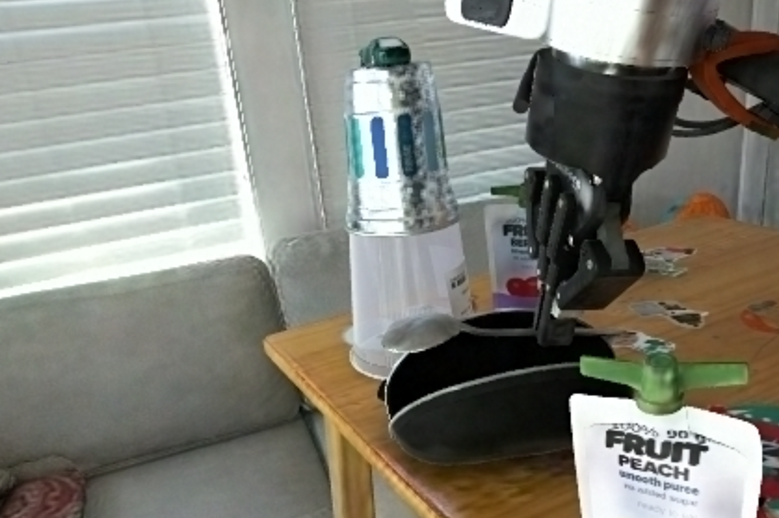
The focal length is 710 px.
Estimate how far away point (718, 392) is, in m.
0.511
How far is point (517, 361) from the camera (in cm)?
52.3
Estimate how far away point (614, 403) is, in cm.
30.5
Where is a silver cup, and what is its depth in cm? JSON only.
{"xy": [396, 166], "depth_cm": 52.8}
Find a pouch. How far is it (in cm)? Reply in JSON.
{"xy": [646, 517], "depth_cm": 31.3}
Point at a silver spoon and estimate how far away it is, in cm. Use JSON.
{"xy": [411, 331], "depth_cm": 43.7}
